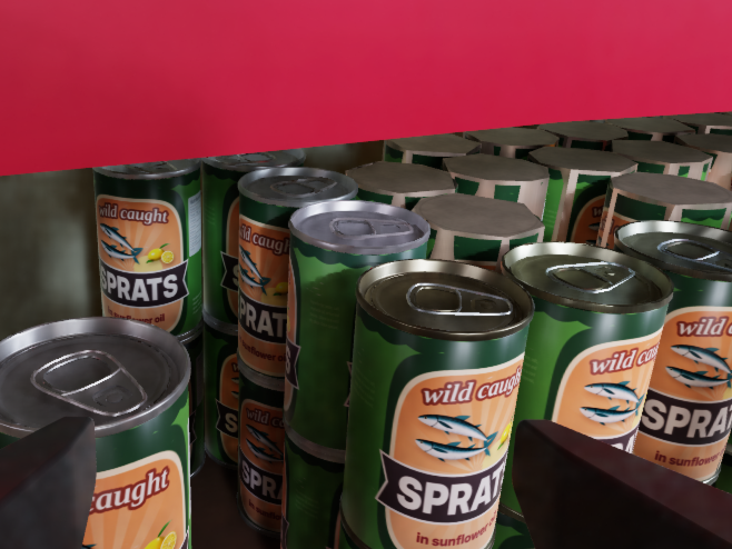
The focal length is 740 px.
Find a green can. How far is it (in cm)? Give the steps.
Position in the image: (458, 368)
Edges: (349, 402), (511, 430)
Apparent span = √((511 - 349)² + (430 - 402)²) = 164 px
Physical span ≈ 5.0 cm
Distance from the camera = focal length × physical span / apparent span = 740 × 5.0 / 164 = 22.6 cm
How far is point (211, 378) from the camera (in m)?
0.406
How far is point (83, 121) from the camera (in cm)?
10.8
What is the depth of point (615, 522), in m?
0.080
